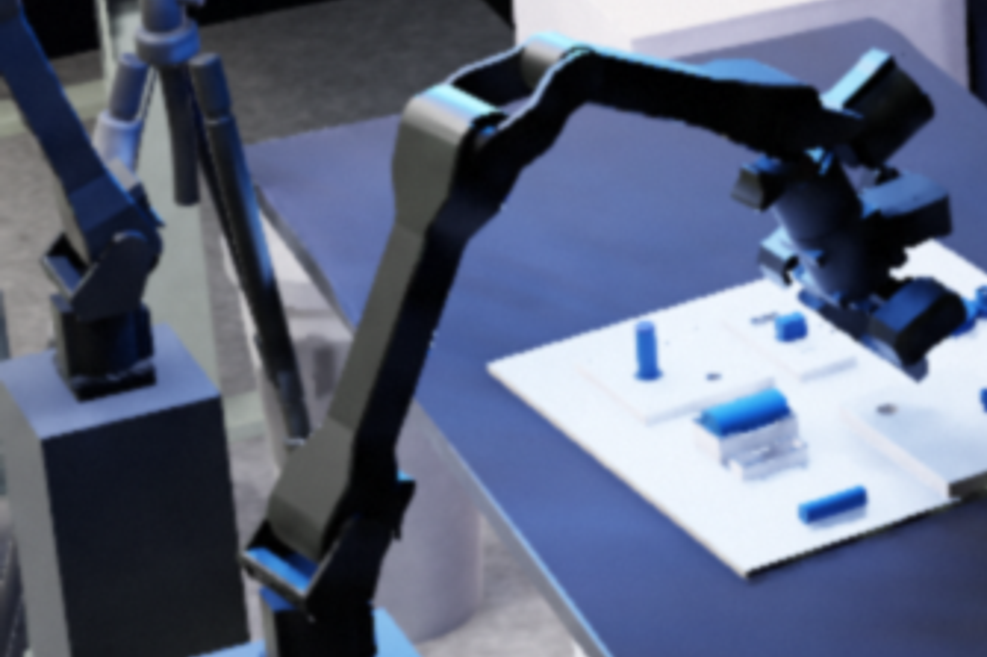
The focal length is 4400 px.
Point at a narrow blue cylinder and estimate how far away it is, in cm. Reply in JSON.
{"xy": [844, 496], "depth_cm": 305.5}
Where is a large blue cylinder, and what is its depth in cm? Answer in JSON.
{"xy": [764, 410], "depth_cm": 314.7}
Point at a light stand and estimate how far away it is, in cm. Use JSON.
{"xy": [204, 116], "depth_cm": 357.3}
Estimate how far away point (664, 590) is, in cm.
299.1
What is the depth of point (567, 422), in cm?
320.6
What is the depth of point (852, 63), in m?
3.794
